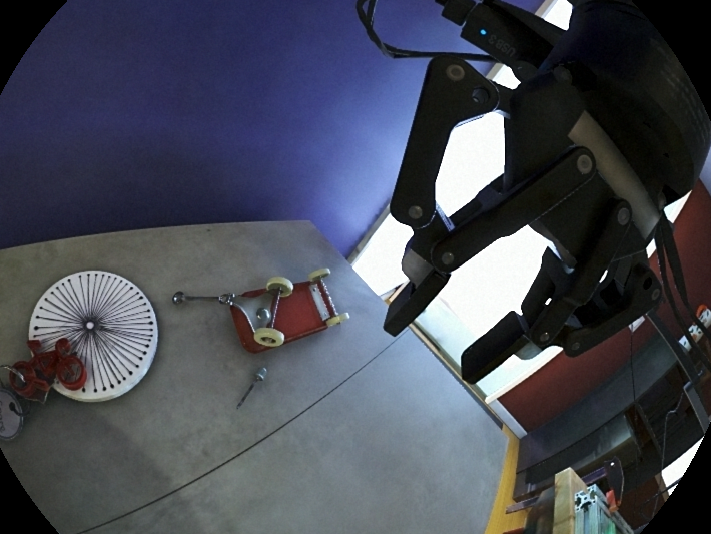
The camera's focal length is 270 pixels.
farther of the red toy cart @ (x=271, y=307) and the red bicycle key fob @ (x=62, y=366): the red toy cart
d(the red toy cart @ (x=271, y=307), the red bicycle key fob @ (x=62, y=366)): 16.4 cm
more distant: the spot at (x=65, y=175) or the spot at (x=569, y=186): the spot at (x=65, y=175)
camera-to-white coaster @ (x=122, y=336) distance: 12.7 cm
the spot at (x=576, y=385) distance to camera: 125.1 cm
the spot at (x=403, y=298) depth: 11.4 cm
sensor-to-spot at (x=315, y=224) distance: 50.8 cm
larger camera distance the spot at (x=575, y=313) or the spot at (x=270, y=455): the spot at (x=270, y=455)
